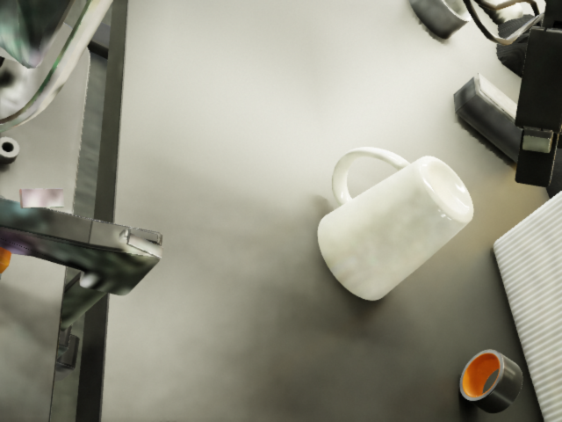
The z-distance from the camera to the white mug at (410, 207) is 0.528 meters.
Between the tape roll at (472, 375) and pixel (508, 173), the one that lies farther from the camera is pixel (508, 173).
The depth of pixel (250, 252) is 0.521 meters.
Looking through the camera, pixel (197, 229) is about 0.499 meters away.
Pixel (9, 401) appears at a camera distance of 0.306 meters.
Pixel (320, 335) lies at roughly 0.522 meters from the camera.
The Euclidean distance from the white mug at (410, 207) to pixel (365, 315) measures 0.098 meters.
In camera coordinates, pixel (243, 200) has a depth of 0.548 meters.
